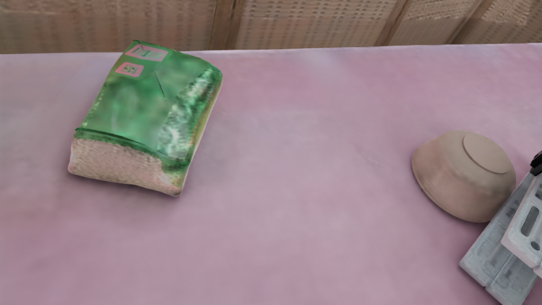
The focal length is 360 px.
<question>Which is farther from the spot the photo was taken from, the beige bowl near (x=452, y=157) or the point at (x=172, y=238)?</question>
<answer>Between the beige bowl near (x=452, y=157) and the point at (x=172, y=238), the greater distance from the camera belongs to the beige bowl near (x=452, y=157).</answer>
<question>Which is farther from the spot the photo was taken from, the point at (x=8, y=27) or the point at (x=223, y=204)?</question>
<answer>Between the point at (x=8, y=27) and the point at (x=223, y=204), the greater distance from the camera belongs to the point at (x=8, y=27).</answer>
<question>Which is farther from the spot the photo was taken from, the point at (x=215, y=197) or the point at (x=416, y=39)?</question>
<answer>Between the point at (x=215, y=197) and the point at (x=416, y=39), the greater distance from the camera belongs to the point at (x=416, y=39).</answer>
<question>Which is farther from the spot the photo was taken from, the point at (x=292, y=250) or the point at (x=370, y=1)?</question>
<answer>Between the point at (x=292, y=250) and the point at (x=370, y=1), the greater distance from the camera belongs to the point at (x=370, y=1).</answer>
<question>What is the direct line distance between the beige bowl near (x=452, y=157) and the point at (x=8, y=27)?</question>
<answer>The distance separating the beige bowl near (x=452, y=157) and the point at (x=8, y=27) is roughly 0.726 meters.</answer>
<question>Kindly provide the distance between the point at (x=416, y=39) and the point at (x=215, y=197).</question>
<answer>In the real scene, the point at (x=416, y=39) and the point at (x=215, y=197) are separated by 1.097 meters, point to point.</answer>
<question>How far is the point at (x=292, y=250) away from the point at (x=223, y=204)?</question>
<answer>A string stretched from the point at (x=292, y=250) to the point at (x=223, y=204) would measure 0.076 meters.</answer>
